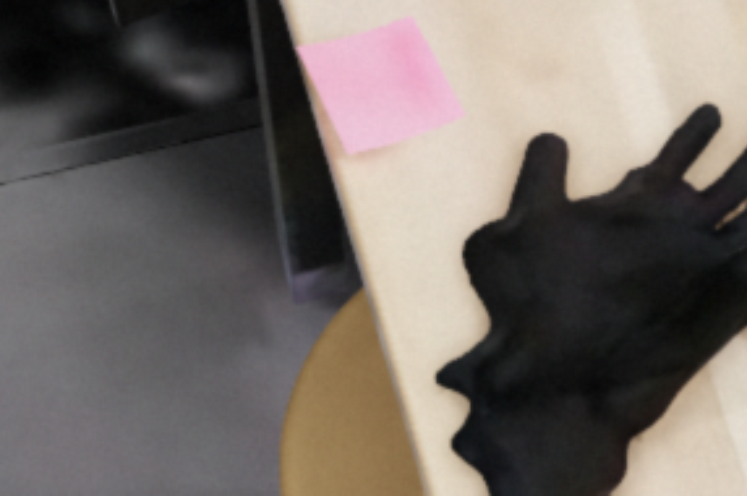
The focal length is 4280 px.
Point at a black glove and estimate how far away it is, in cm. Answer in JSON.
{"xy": [557, 408], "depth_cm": 245.0}
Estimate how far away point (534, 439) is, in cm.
244.5
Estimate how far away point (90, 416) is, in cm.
357.7
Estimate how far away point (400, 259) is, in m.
2.517
